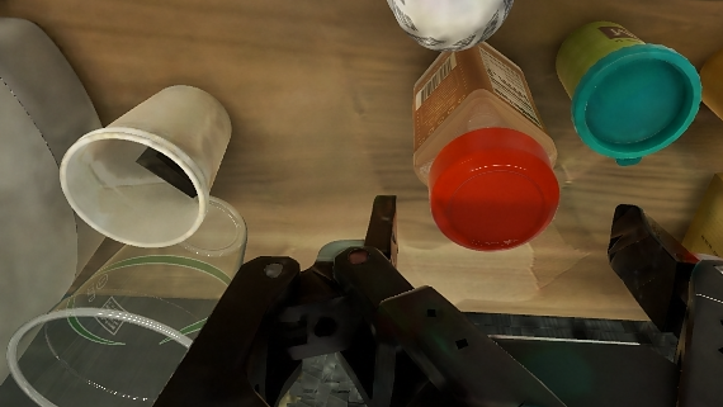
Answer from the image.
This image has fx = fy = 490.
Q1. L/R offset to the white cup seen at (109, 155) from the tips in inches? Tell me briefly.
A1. From here, 7.1 inches left.

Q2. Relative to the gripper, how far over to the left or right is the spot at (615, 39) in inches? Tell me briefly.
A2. Around 2.3 inches right.

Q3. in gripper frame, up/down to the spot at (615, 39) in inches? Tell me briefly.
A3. Target offset 2.1 inches up.

